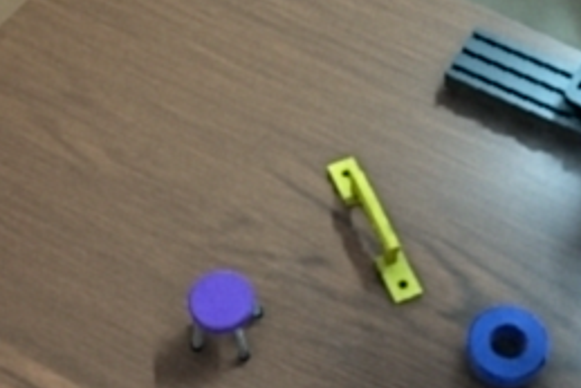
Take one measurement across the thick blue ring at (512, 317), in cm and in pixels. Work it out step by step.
Real size ≈ 6.0 cm
Opposite edges: (467, 346), (549, 346)
Size in pixels = 549 - 467 = 82 px
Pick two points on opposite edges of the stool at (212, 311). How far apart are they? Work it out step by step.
Real size ≈ 4.3 cm
Opposite edges: (188, 306), (248, 319)
Size in pixels = √((248 - 188)² + (319 - 306)²) = 61 px
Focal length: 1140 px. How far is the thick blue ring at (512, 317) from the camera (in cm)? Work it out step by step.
Distance = focal length · real size / size in pixels = 1140 · 6.0 / 82 = 83.4 cm
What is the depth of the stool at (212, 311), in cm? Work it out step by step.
Distance = focal length · real size / size in pixels = 1140 · 4.3 / 61 = 80.4 cm
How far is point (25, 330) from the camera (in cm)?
84.7
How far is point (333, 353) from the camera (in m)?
0.851
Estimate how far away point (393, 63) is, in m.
1.003
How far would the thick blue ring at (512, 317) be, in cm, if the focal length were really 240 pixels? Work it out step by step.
Distance = focal length · real size / size in pixels = 240 · 6.0 / 82 = 17.6 cm
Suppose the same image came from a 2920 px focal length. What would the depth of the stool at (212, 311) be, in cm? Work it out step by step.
Distance = focal length · real size / size in pixels = 2920 · 4.3 / 61 = 205.8 cm
